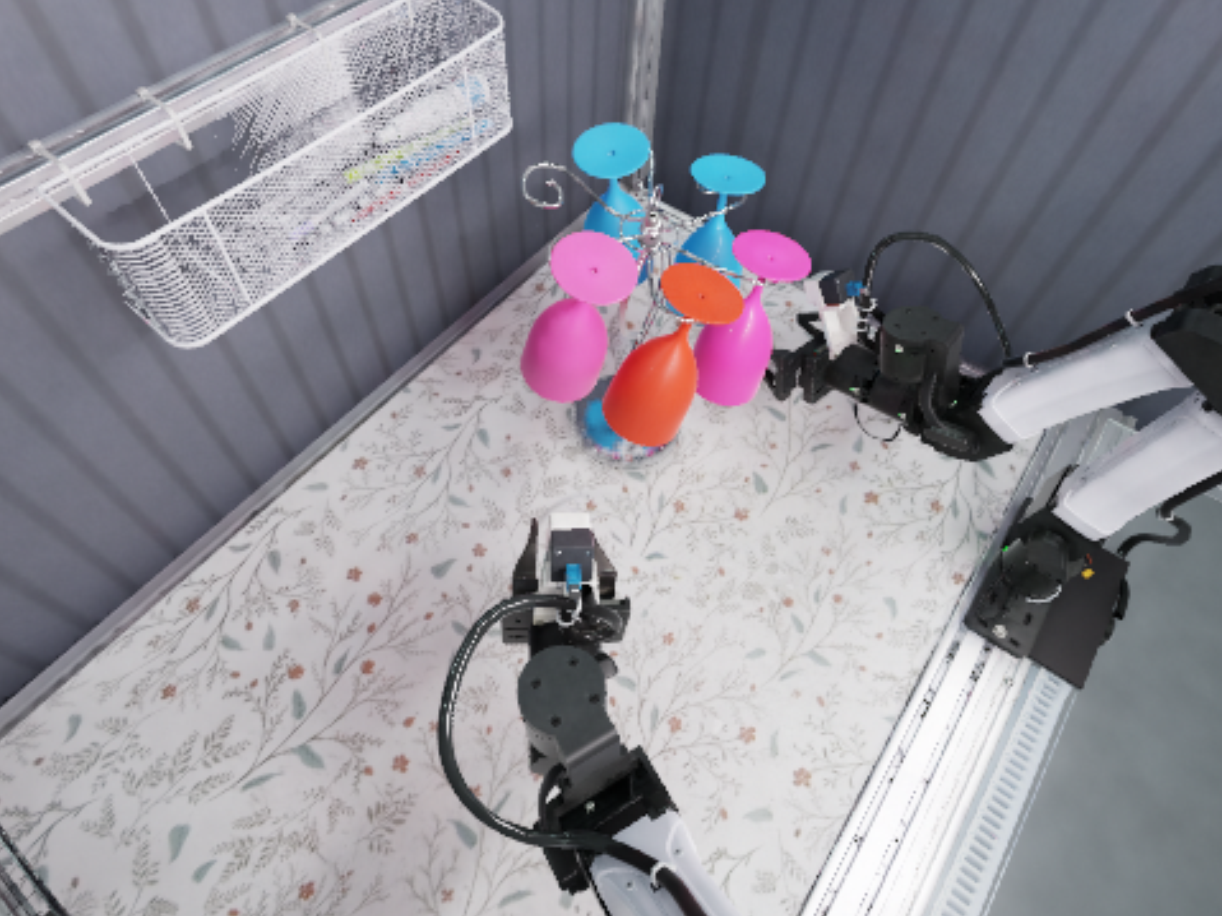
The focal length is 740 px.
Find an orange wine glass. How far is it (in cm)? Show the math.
Pixel: (646, 389)
Edge pixels: (622, 364), (693, 399)
Span in the image = √((693 − 622)² + (399 − 364)²) = 79 px
Physical span ≈ 7.4 cm
Depth = focal length × physical span ÷ span in the image = 740 × 7.4 ÷ 79 = 69.3 cm
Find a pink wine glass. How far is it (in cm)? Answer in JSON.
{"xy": [575, 325], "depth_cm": 67.5}
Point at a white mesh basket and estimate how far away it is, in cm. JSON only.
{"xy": [340, 241], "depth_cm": 64.1}
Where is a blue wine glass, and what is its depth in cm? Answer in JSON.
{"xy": [626, 156], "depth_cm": 72.7}
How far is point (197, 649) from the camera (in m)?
0.793
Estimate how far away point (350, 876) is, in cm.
68.2
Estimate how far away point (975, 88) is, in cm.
84.0
